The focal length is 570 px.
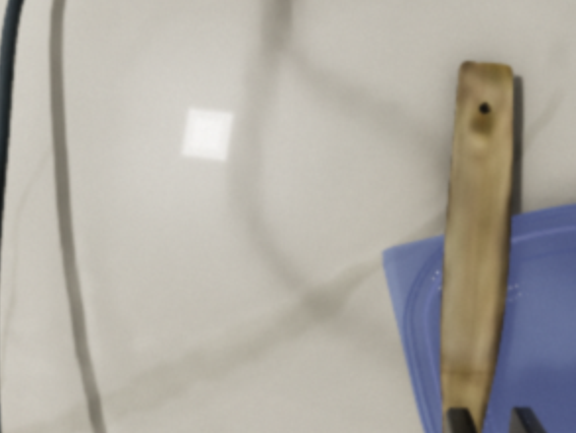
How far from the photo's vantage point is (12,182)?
0.28 metres

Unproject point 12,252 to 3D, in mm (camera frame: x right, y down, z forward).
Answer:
(-147, 15, 278)

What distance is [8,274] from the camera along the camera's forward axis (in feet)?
0.92

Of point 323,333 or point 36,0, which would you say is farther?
point 36,0

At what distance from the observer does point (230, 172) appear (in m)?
0.25

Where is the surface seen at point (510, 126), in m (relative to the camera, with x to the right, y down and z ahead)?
(0.086, -0.037, 0.210)

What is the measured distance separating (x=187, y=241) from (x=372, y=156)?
0.298ft

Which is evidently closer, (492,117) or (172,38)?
(492,117)

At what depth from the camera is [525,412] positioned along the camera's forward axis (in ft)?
0.47

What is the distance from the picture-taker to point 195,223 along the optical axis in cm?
25.6

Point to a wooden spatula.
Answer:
[476, 284]

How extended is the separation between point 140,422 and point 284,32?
19.8 cm

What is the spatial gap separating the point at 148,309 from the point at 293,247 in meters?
0.08

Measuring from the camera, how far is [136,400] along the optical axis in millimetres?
269

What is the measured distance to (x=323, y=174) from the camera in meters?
0.24

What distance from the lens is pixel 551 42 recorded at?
0.719ft

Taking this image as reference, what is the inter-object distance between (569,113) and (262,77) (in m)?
0.13
